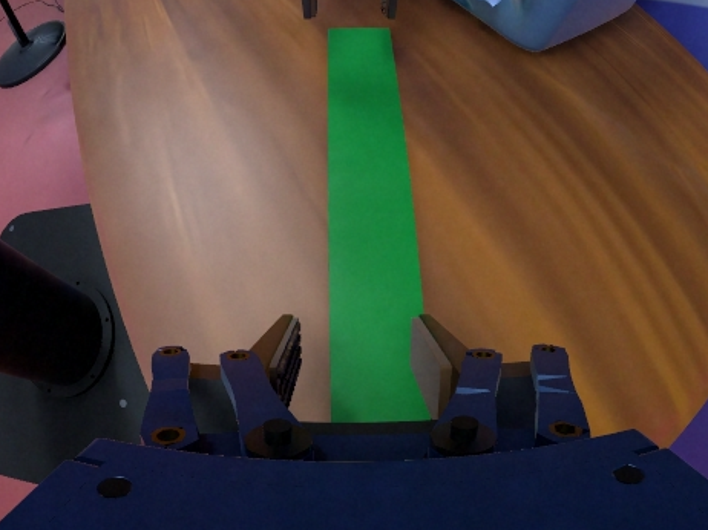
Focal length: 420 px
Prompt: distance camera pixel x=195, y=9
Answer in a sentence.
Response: The depth is 0.319 m.

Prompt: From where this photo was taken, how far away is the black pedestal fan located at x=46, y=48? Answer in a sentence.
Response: It's about 1.289 m away.

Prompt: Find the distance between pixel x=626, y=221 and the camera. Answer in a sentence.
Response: It's about 0.247 m away.

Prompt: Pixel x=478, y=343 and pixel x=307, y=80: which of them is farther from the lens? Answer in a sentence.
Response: Pixel x=307, y=80 is the more distant one.

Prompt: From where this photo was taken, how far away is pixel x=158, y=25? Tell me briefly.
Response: Roughly 0.312 m from the viewpoint.

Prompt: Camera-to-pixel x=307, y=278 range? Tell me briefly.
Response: 0.229 m, roughly.

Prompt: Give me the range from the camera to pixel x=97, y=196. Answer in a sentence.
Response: It's roughly 0.246 m from the lens.

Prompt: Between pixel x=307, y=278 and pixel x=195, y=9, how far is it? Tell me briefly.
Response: Approximately 0.285 m.

